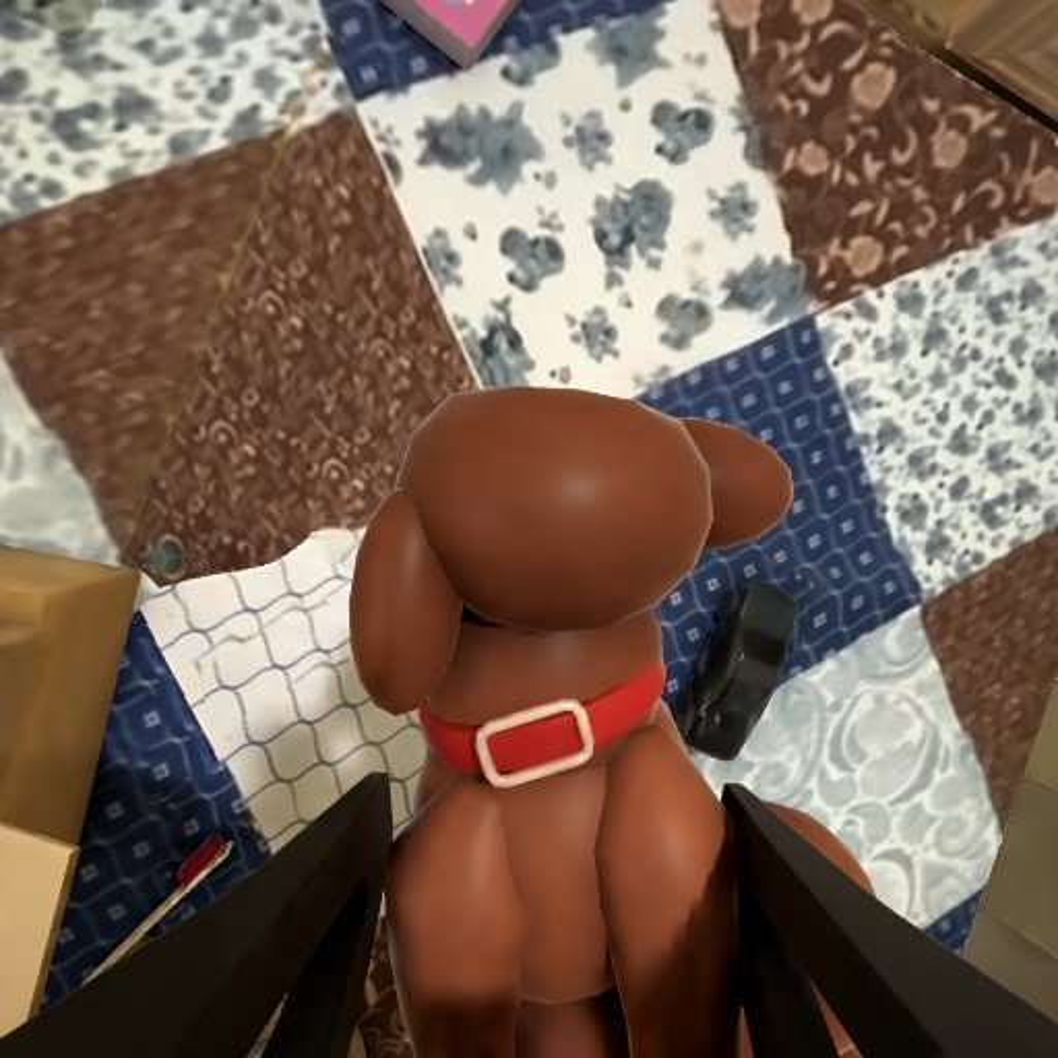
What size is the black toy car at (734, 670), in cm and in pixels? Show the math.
Physical span ≈ 10.4 cm
Endpoints: (698, 752), (773, 585)
Apparent span = sqrt((773 - 698)^2 + (752 - 585)^2) = 183 px
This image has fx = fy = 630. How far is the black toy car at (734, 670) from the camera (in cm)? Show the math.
Distance = focal length * physical span / apparent span = 630 * 10.4 / 183 = 35.8 cm
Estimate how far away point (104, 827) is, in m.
0.314
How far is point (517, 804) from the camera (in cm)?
9.4
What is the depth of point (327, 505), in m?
0.329
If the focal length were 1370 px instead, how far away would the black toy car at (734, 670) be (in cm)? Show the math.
Distance = focal length * physical span / apparent span = 1370 * 10.4 / 183 = 77.9 cm
